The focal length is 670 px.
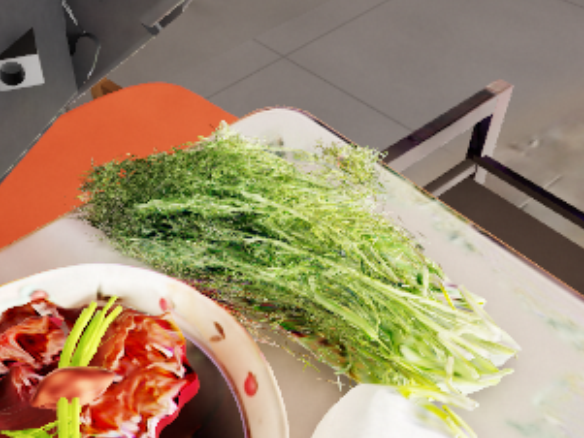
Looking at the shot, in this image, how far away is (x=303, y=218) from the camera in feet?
1.470

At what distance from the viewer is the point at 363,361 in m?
0.427

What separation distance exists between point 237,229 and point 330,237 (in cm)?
6.6

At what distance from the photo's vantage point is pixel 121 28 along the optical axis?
0.758 feet

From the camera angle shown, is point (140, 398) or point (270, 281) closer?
point (140, 398)

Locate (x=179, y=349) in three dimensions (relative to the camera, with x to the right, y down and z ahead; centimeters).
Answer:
(-6.5, 7.6, 38.1)

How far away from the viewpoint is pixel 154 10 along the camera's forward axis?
0.741ft

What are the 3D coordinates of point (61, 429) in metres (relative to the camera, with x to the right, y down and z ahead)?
(-0.118, 0.108, 0.327)

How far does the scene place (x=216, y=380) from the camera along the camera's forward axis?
1.278ft

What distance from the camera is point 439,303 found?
0.413 m

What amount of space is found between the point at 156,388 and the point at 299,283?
0.416 feet

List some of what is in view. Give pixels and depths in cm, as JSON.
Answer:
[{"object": "crumpled white sheet", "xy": [363, 435], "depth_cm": 35.5}]

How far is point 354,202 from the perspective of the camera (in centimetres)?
47.3

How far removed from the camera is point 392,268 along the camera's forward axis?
0.440m

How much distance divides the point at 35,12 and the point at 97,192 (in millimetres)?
328

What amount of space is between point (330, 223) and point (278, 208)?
0.123ft
